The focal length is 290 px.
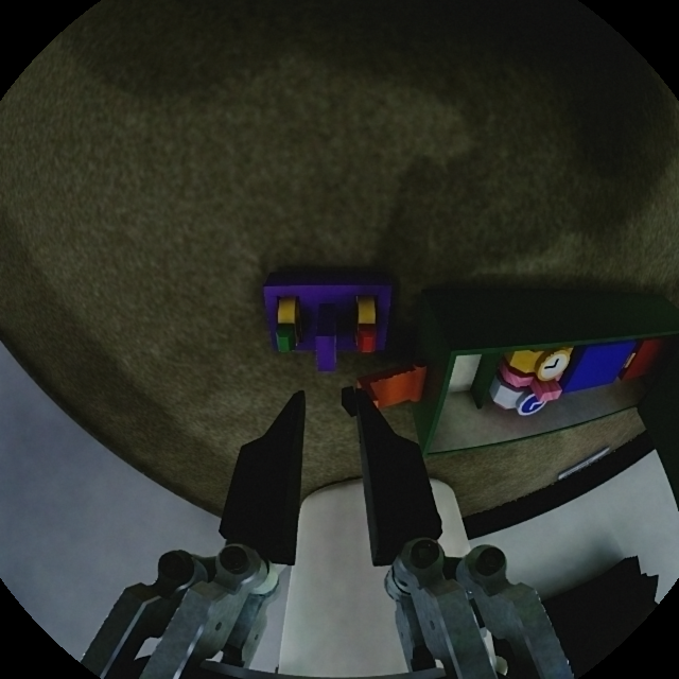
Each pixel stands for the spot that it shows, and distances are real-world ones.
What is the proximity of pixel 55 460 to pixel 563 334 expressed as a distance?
466 mm

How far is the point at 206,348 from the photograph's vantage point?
7.04 inches

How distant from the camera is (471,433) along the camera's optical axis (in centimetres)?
17.0

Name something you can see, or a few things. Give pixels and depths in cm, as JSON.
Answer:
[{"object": "ruby ring", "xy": [363, 314], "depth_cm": 13.3}, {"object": "emerald ring", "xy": [284, 330], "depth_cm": 12.8}, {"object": "ring holder", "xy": [316, 305], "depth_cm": 14.0}, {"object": "white watch", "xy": [500, 388], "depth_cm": 16.1}]

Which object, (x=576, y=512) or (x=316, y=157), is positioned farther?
(x=576, y=512)

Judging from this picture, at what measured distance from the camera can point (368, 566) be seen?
20.0 cm

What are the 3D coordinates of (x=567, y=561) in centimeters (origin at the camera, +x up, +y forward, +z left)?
(-37.4, 26.4, -38.3)

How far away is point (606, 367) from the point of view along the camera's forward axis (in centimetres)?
14.5

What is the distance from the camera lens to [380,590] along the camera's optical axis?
0.18m

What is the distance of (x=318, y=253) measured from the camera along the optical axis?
0.14m

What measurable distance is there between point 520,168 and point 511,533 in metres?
0.55

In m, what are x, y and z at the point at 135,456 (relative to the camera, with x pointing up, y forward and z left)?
(-0.158, 0.294, 0.275)

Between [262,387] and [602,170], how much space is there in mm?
274

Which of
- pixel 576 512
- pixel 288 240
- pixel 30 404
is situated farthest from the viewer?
pixel 576 512

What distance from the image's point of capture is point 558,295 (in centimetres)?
14.1

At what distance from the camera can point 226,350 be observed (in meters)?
0.18

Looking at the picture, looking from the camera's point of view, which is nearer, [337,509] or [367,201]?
[367,201]

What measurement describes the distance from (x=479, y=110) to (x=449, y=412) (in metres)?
0.18
